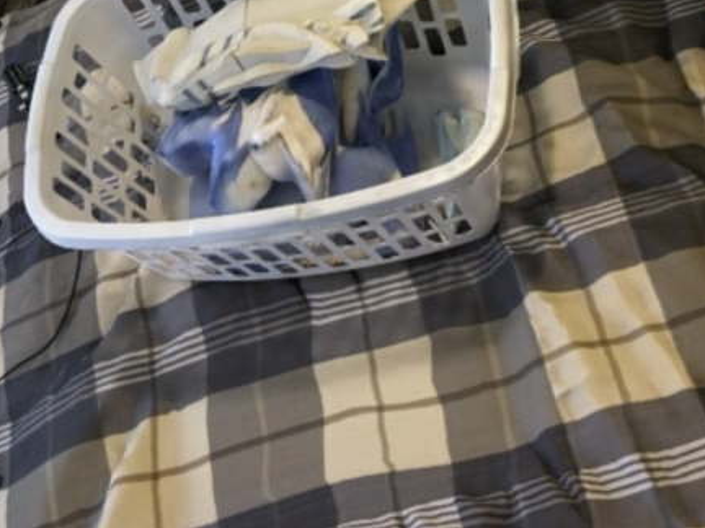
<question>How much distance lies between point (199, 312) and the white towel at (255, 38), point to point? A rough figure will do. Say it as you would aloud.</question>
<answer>Thirty-nine centimetres.</answer>
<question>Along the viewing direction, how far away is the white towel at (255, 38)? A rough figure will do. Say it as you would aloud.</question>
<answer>One hundred forty-three centimetres.</answer>
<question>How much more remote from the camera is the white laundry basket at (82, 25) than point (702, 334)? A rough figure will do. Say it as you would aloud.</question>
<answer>Twenty-three centimetres.</answer>
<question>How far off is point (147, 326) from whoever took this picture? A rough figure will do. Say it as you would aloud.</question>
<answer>One hundred sixty-seven centimetres.</answer>
